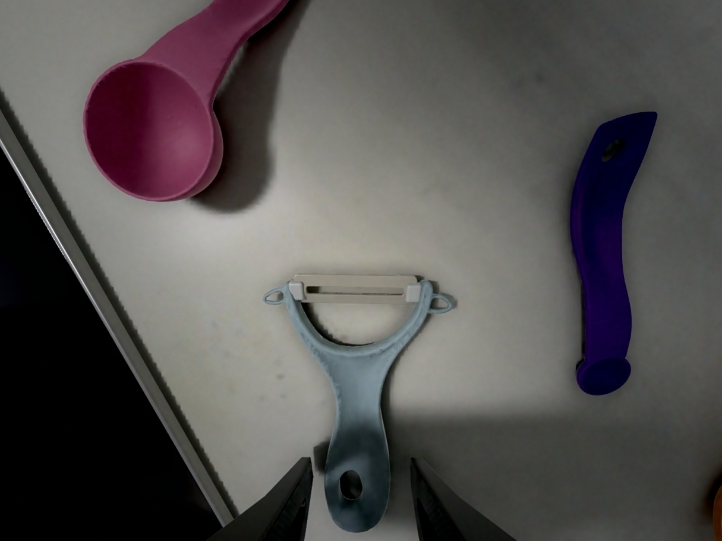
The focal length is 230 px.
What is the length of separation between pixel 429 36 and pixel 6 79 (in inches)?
6.33

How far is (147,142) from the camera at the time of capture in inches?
3.45

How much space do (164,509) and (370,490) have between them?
0.105 meters

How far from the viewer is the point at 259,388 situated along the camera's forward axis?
109 millimetres

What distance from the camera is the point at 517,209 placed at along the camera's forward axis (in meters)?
0.093

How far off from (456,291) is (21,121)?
187 millimetres

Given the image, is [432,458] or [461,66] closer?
[461,66]

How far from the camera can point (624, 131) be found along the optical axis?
7.4 centimetres

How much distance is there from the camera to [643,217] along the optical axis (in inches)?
3.62

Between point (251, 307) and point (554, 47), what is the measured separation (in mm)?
152

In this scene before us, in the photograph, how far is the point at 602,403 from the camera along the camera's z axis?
4.15 inches

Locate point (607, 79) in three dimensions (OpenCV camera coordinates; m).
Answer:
(0.088, -0.068, 0.085)

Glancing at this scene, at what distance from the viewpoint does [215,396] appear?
11.1cm

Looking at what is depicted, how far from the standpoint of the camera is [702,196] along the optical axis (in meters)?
0.090

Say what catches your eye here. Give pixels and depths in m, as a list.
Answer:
- purple measuring spoon (597, 232): 0.091 m
- pale blue peeler (356, 436): 0.104 m
- pink measuring spoon (161, 138): 0.089 m

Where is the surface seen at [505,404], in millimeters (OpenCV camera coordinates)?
(67, 62, 107)
